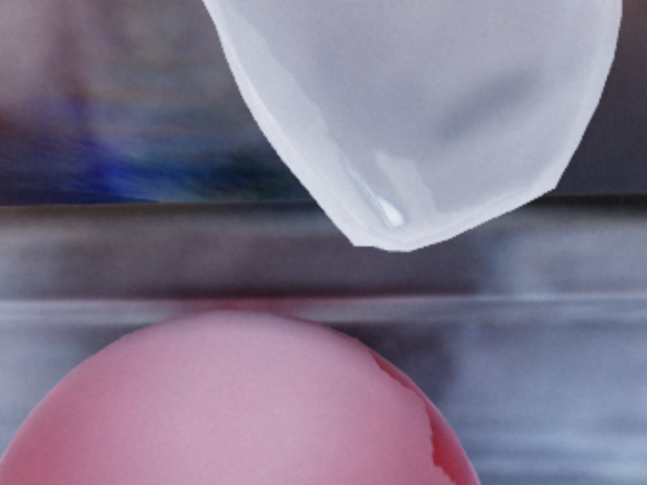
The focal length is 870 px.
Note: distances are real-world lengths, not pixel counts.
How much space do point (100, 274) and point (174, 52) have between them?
4.5 centimetres

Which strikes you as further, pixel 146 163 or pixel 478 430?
pixel 146 163

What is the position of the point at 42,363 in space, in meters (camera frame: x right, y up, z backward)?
(-0.040, -0.017, -0.121)

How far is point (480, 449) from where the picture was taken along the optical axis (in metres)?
0.126

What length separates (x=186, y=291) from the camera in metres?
0.096

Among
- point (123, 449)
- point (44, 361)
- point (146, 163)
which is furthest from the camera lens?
point (146, 163)

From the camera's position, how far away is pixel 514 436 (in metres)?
0.125

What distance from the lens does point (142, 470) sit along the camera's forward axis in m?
0.076

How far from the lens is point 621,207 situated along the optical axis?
89 mm

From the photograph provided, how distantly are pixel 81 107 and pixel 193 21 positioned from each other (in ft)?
0.089

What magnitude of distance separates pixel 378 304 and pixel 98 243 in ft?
0.108

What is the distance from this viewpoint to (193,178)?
14.4cm

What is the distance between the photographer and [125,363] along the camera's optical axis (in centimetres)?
8.8

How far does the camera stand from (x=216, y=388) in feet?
0.268

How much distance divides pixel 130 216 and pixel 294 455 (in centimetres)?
3.1

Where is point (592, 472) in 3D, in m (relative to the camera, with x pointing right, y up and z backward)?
(0.039, -0.033, -0.127)

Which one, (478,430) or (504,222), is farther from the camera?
(478,430)

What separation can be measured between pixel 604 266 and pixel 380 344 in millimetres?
35

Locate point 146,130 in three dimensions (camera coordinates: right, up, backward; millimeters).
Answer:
(-28, 18, -138)

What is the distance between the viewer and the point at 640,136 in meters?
0.144

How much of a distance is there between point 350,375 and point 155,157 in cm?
6.8

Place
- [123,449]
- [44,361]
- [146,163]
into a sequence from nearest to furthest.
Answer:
[123,449] < [44,361] < [146,163]
